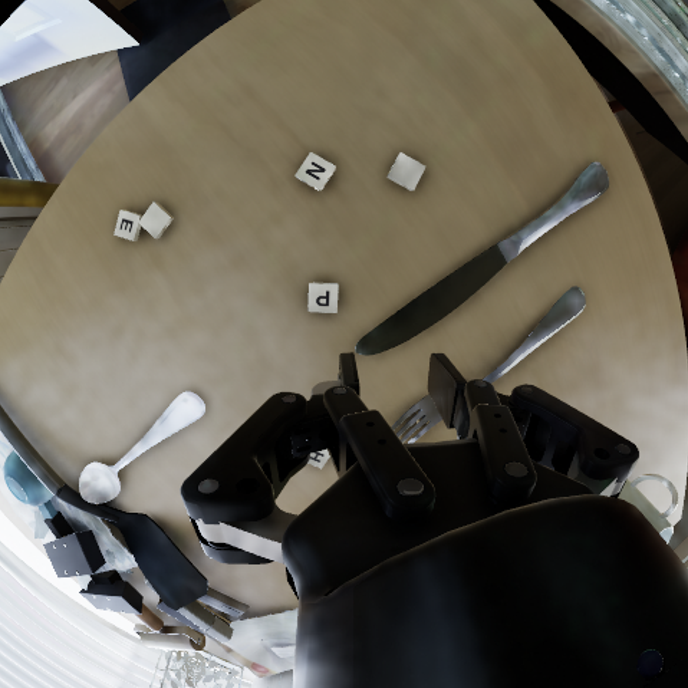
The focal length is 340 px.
how far away is the grey stapler at (216, 629) from the camera in this shot
(A) 28.0 centimeters
(B) 16.9 centimeters
Answer: A
Tell me the distance from the viewpoint to the table knife at (486, 267).
(A) 21.7 centimeters
(B) 12.9 centimeters
(C) 7.7 centimeters
(D) 36.5 centimeters
Answer: A
What distance separates the black spatula at (168, 582) from the camera?
(A) 59.5 centimeters
(B) 27.1 centimeters
Answer: B
Estimate how far from the lens the spoon at (191, 407) is.
(A) 16.0 centimeters
(B) 24.3 centimeters
Answer: B
closest to cam between the spot at pixel (461, 61) and the fork at (569, 310)?
(A) the spot at pixel (461, 61)
(B) the fork at (569, 310)
Answer: A
Need to know if the spot at pixel (101, 186) is further from the camera than the spot at pixel (602, 539).
(A) Yes
(B) No
Answer: A
how far between the fork at (569, 310) and the spoon at (191, 407)
(A) 50.3 centimeters
(B) 30.3 centimeters
Answer: B
